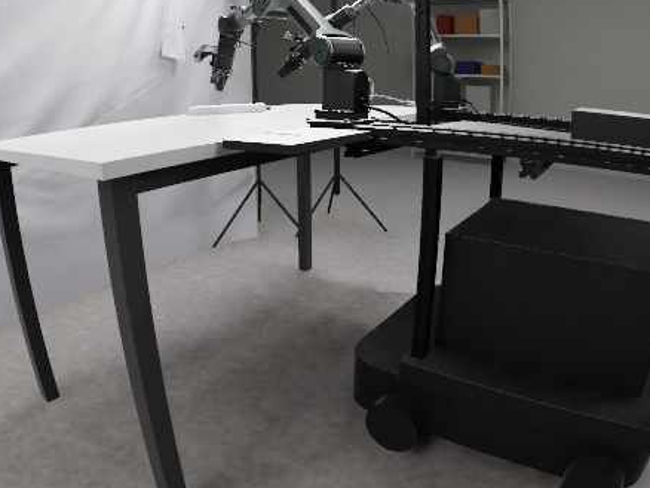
<question>Report the depth value at the point at (98,462). I need it in meters. No need to be exact.</question>
<answer>The camera is 1.0m from the point at (98,462).</answer>
<question>If I'm looking through this camera, how far away is the point at (202,86)? I need it in meters. No need to be exact.</question>
<answer>2.2m from the camera.</answer>
<question>In this picture, how far from the camera is the point at (575,467)? I need it in meters. No need to be exact.</question>
<answer>Approximately 0.8m.</answer>
<question>Figure out the depth difference between the point at (89,123) and the closer point at (395,365)
I need it in meters. No need to be exact.</question>
<answer>The gap is 0.6m.</answer>
<question>What's the distance between the point at (395,365) and the point at (89,123)? I need it in meters. No need to be exact.</question>
<answer>They're about 1.5m apart.</answer>
<question>Tell me if the point at (86,347) is nearer to the camera than 2m. True or false?</question>
<answer>True</answer>
<question>Camera-to-point at (218,241) range? I need it in meters. No need to be exact.</question>
<answer>About 2.5m.</answer>
<question>What is the distance between the point at (98,462) and the point at (218,241), measured point to point? I need it in meters. No need to be exact.</question>
<answer>Estimated: 1.6m.</answer>
